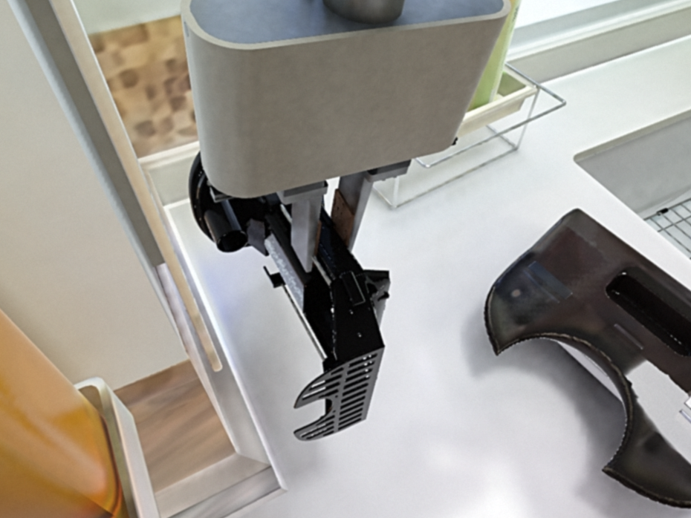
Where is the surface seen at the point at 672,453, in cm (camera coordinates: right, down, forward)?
(24.6, 14.7, 37.9)

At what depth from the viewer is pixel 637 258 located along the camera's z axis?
1.547 ft

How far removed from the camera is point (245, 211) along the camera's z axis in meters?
0.419

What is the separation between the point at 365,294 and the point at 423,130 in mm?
104

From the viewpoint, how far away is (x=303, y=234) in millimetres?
329

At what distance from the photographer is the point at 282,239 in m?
0.383

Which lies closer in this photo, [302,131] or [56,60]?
[56,60]

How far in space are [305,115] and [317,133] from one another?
0.57 inches

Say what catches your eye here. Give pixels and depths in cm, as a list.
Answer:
- wire bottle caddy [530, 119]: 57.8 cm

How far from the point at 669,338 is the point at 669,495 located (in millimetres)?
139

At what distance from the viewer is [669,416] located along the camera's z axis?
39.1cm

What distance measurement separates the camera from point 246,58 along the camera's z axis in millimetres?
195

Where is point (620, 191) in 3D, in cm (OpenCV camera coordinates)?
(46.0, -11.4, 85.1)

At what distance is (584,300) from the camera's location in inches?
17.81

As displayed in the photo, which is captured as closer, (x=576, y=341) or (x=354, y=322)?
(x=354, y=322)

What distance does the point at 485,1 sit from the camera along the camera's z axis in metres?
0.243

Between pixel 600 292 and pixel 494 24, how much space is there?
30.3cm
